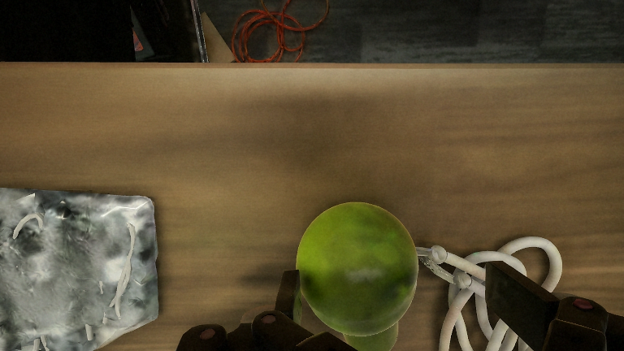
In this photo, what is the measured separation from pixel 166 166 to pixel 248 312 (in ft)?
0.332

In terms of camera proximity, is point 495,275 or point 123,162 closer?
point 495,275

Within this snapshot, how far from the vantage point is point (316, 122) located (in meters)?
0.180

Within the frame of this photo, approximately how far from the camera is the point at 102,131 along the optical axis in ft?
0.577

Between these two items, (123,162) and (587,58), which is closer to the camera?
(123,162)

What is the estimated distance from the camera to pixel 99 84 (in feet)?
0.555

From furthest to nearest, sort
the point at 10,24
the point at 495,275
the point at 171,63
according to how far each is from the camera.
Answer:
the point at 10,24 > the point at 171,63 > the point at 495,275

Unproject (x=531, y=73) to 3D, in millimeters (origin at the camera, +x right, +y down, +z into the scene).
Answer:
(118, -55, 177)

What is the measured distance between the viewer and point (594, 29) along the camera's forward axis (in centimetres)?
119.1

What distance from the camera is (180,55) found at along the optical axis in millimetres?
1155

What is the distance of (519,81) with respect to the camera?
178 mm

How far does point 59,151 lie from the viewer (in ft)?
0.584

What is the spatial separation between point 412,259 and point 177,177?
0.132m

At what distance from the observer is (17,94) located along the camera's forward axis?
0.554 feet

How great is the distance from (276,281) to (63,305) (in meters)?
0.123

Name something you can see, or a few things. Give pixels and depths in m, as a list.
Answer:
- green pear [361, 275]: 0.139 m
- white rope [478, 275]: 0.189 m

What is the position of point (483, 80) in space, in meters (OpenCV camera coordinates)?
(0.092, -0.051, 0.177)

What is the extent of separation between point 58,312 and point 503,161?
27.3 centimetres
